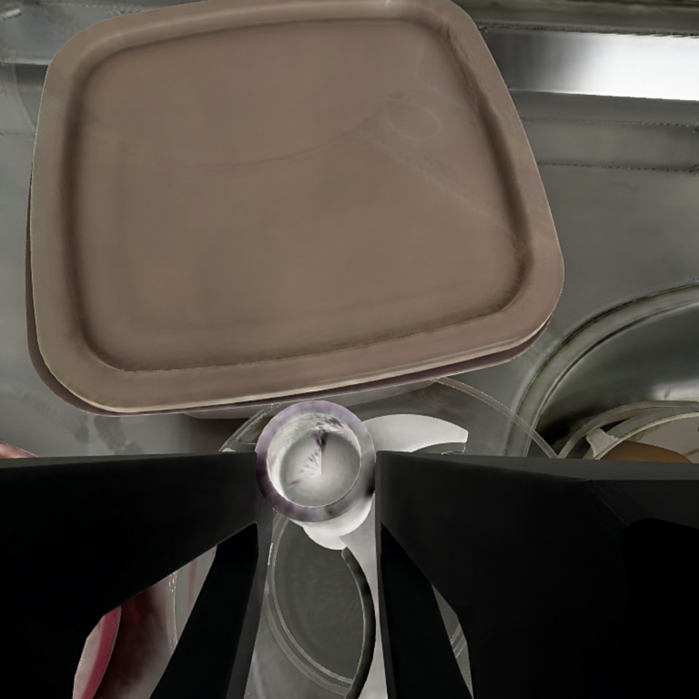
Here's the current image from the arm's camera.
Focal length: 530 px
- the beige lid at pixel (410, 214) L-R distance from jaws (centimeters; use signs: + is right): 2.4
- fingertips → the container at pixel (36, 358) (centimeters): 11.1
- the beige lid at pixel (410, 214) forward distance from tips along the gripper's axis (centimeters): 9.6
